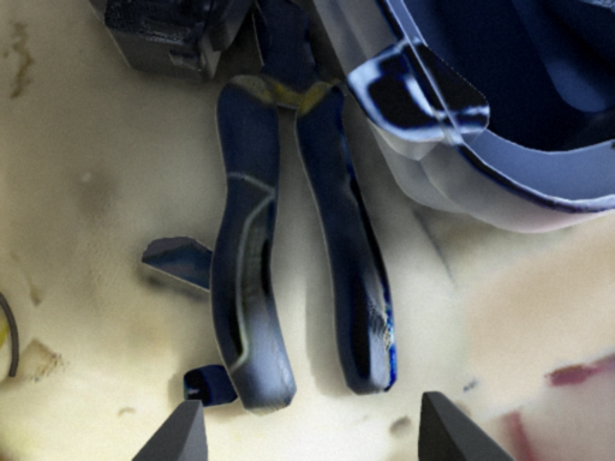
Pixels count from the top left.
Camera-to-dark grey cable near (11, 317) range, in cm? 24.2
Find the depth of the spot at pixel (251, 307). Use cm. 22.0
How far off is the spot at pixel (370, 351) from whoever took this picture, in cm? 22.6
